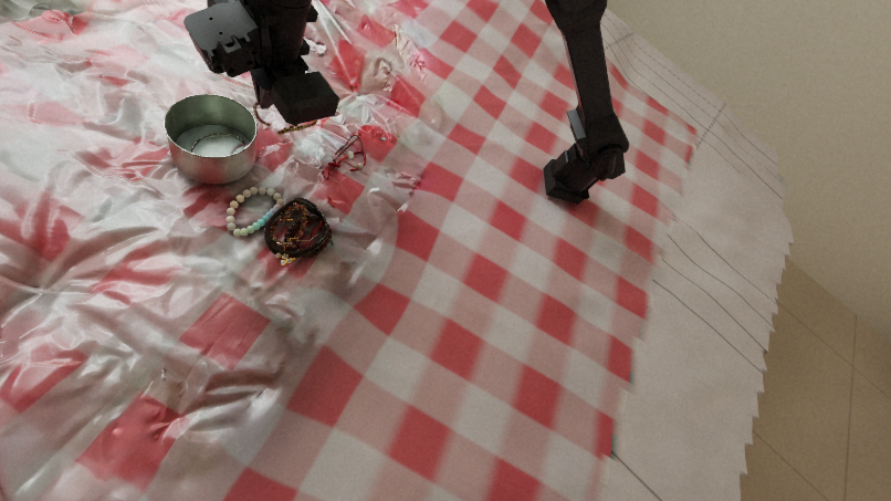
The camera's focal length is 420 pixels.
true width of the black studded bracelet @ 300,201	79mm.
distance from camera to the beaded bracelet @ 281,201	524mm.
